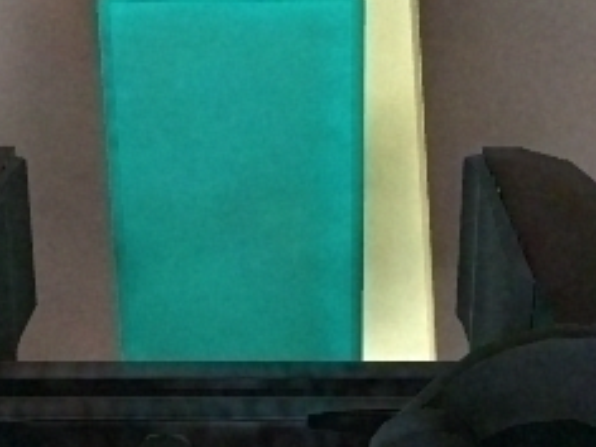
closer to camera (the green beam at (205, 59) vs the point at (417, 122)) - The green beam at (205, 59).
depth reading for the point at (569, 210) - 13 cm.
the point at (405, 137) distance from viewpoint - 18 cm.
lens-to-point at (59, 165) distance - 21 cm.
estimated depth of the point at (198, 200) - 15 cm.
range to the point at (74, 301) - 22 cm.
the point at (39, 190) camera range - 21 cm.
